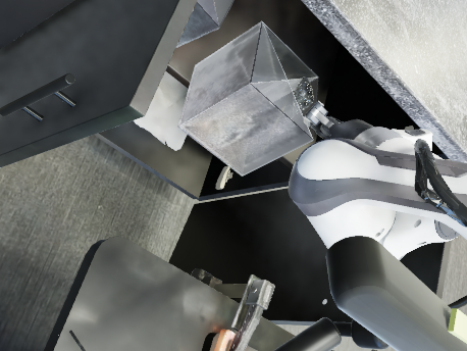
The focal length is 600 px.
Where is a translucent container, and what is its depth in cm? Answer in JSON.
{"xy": [243, 77], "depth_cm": 88.0}
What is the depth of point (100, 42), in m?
0.719
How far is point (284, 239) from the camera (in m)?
1.204
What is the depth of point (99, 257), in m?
0.549
